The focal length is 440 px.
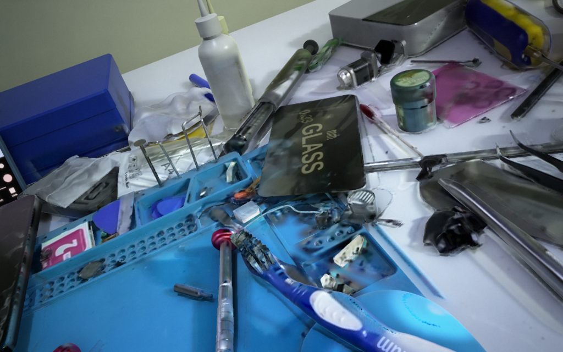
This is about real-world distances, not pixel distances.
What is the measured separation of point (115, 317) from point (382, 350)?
16.2 centimetres

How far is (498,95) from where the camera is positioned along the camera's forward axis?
33.7 cm

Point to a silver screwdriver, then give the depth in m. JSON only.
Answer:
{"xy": [223, 309], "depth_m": 0.224}

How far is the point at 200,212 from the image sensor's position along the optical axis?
12.36 inches

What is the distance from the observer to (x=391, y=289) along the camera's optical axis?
0.218 metres

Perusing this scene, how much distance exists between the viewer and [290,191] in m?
0.290

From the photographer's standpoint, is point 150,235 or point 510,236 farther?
point 150,235

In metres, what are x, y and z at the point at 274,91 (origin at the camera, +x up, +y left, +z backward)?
(0.080, 0.006, -0.412)

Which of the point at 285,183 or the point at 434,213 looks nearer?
the point at 434,213

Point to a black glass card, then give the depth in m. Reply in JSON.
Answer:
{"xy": [310, 153], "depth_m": 0.327}

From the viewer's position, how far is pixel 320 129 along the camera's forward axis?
35.5 centimetres

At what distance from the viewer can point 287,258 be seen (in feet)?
0.844

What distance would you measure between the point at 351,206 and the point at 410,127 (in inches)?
3.90

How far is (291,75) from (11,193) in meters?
0.282

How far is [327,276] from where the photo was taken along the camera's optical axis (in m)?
0.235

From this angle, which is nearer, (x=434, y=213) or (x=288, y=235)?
(x=434, y=213)

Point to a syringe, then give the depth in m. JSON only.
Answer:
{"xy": [285, 78], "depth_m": 0.429}

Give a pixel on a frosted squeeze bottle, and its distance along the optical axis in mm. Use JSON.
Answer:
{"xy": [222, 65], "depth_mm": 370}

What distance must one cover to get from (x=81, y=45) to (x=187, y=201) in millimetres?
441

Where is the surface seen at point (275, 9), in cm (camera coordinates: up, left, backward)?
(26.7, 1.0, -70.3)

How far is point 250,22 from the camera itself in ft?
2.301
